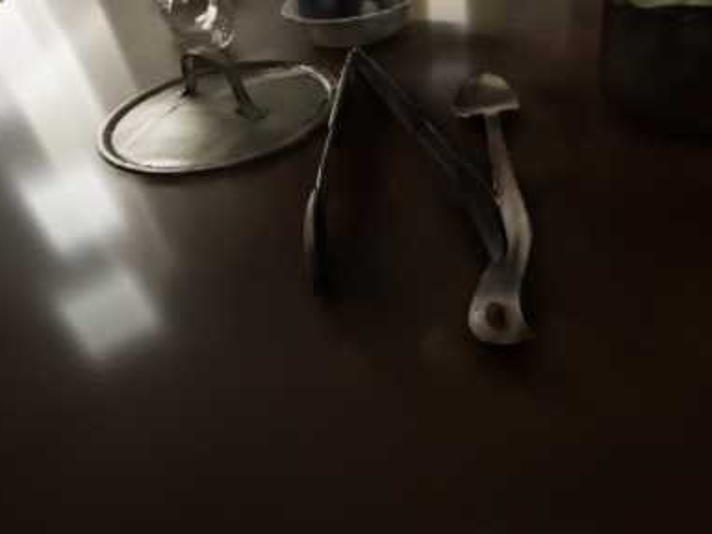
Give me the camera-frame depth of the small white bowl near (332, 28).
52 centimeters, roughly.

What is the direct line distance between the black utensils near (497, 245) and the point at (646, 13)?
Straight line: 17 centimeters.

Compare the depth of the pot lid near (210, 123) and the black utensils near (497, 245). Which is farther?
The pot lid is deeper.

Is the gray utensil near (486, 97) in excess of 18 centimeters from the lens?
Yes

